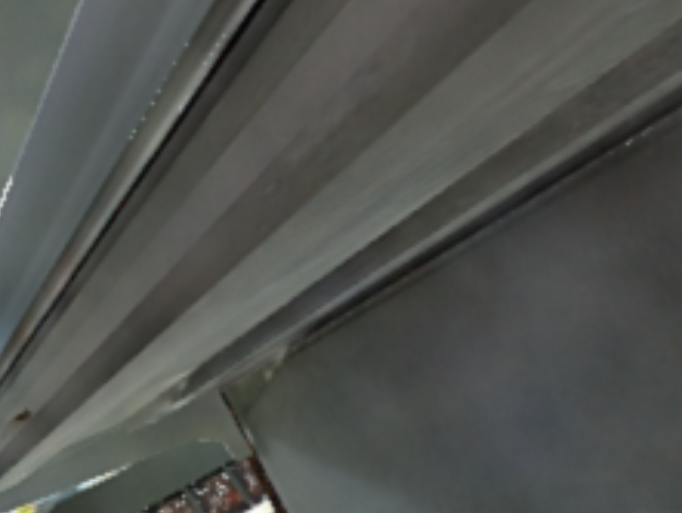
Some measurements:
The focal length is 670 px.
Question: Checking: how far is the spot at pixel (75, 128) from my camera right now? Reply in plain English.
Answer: It's 4 inches away.

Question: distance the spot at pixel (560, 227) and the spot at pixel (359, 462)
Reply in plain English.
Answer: 16 inches

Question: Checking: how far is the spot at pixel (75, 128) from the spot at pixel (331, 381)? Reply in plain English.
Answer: About 27 inches apart.

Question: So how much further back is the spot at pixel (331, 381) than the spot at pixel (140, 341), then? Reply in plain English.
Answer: The spot at pixel (331, 381) is 18 inches farther back.

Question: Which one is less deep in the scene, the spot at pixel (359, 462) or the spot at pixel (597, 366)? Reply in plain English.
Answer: The spot at pixel (597, 366) is closer to the camera.

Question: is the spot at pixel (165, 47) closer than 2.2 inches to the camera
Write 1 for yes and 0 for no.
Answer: 0

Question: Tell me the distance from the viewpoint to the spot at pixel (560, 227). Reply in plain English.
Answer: 20 inches or so.

